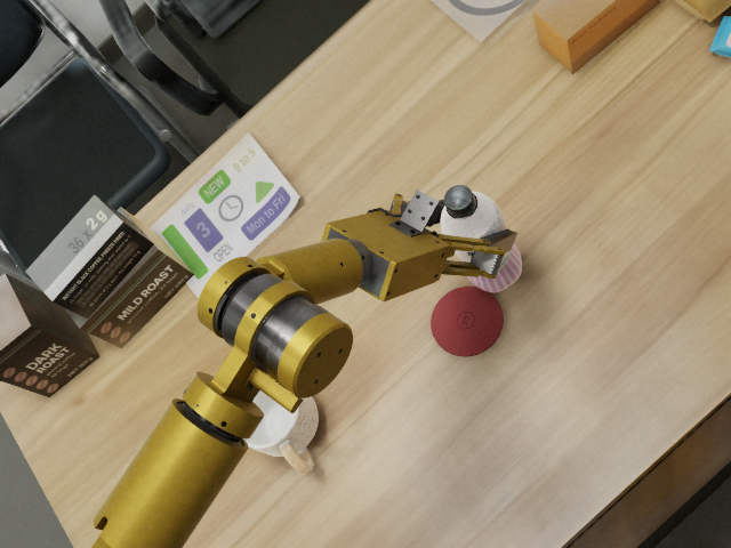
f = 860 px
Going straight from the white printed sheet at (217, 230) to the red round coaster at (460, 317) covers 39 cm.
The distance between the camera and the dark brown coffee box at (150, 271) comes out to 116 cm.
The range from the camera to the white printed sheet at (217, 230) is 124 cm.
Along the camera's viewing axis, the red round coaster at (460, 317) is 108 cm out.
